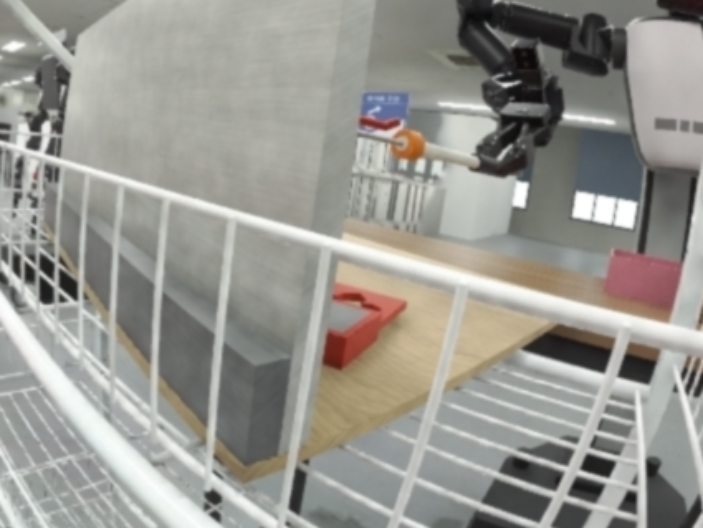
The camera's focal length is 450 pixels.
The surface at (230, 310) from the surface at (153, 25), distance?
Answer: That's roughly 17.3 centimeters.
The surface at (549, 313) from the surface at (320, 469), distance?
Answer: That's roughly 158.4 centimeters.
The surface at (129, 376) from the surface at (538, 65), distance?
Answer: That's roughly 187.5 centimeters.
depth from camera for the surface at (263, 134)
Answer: Maybe 14.5 centimeters.
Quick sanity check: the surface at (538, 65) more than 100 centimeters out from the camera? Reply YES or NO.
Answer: NO
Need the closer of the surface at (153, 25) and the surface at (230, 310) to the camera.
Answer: I'd say the surface at (230, 310).
